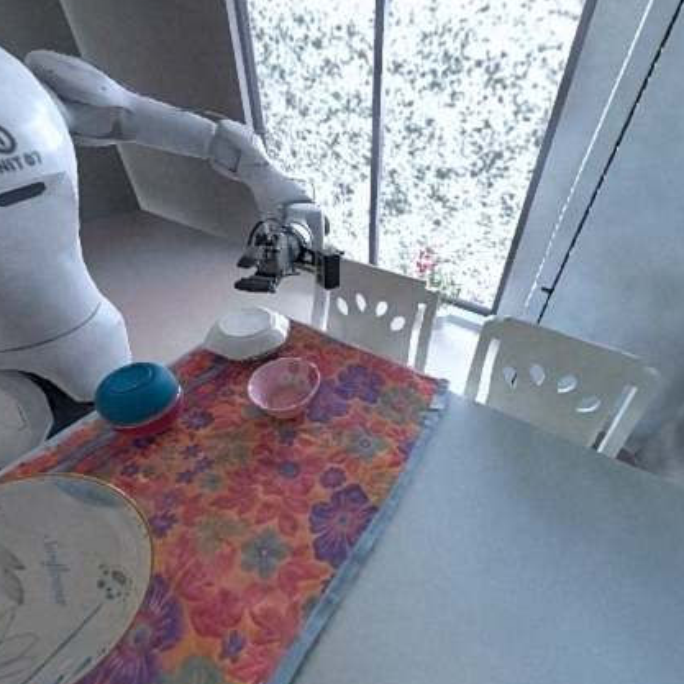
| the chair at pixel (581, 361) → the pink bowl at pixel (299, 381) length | 24.9 inches. |
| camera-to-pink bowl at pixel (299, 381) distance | 30.6 inches. |
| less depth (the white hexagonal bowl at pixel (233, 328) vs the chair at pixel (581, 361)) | The chair. |
